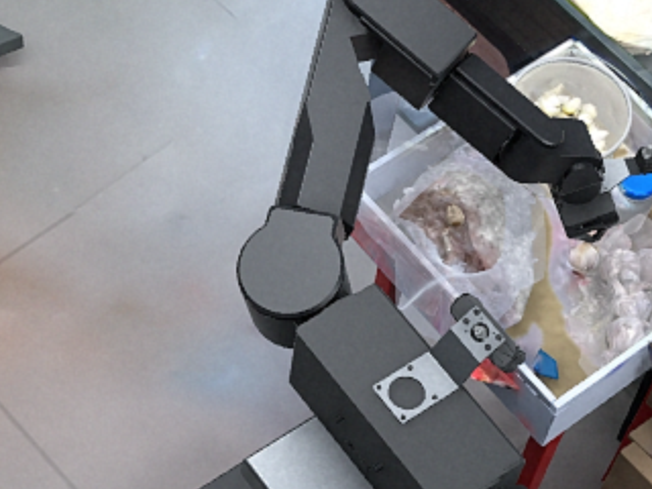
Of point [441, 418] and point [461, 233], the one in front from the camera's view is point [441, 418].
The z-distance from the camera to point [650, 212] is 2.5 m.
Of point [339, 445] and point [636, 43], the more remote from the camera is point [636, 43].
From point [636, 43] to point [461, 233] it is 0.4 m.
